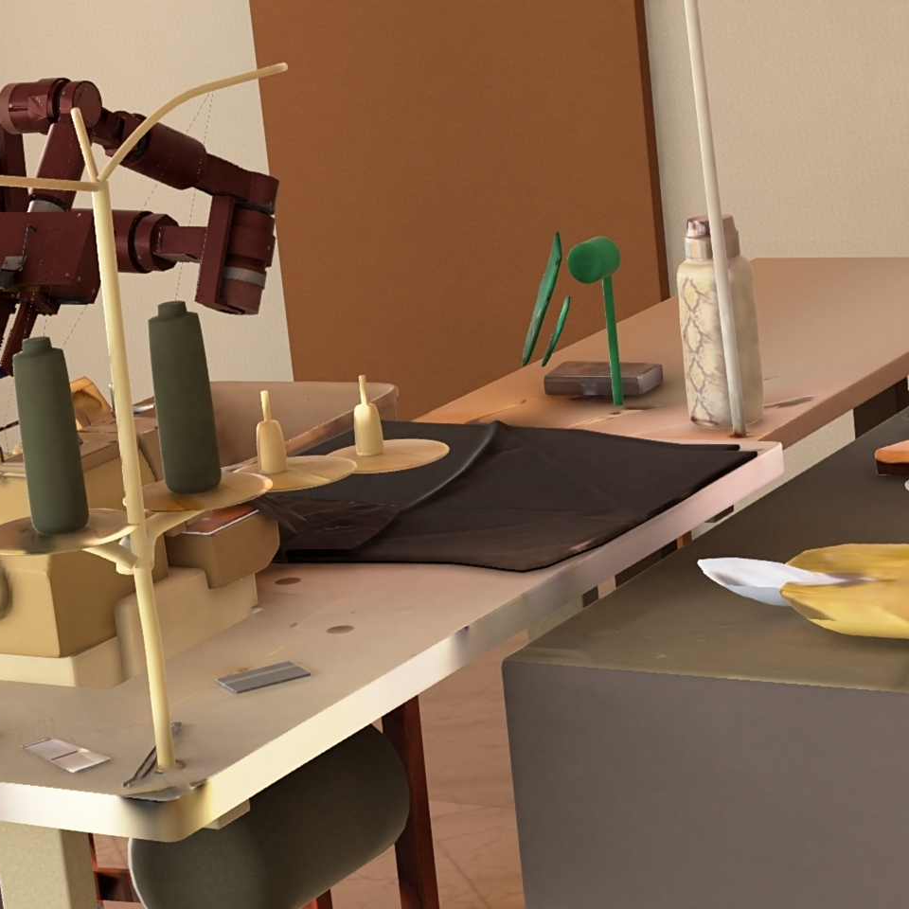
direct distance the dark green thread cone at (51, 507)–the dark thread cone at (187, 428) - 16 centimetres
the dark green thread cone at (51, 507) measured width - 5 centimetres
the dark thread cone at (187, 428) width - 5 centimetres
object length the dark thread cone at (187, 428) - 17 centimetres
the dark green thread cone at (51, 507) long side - 17 centimetres
